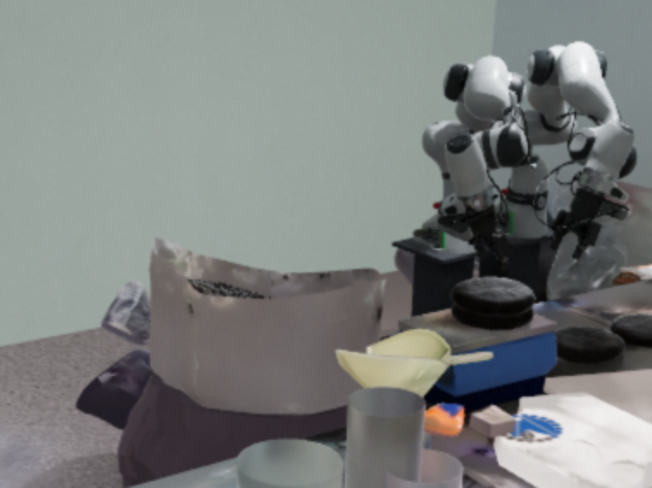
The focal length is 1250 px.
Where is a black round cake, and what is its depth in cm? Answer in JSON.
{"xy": [507, 302], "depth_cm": 312.3}
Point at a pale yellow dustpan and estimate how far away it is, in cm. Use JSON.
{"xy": [421, 349], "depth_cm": 290.5}
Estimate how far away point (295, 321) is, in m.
3.004
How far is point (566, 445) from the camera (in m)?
2.826
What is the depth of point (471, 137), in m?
3.010
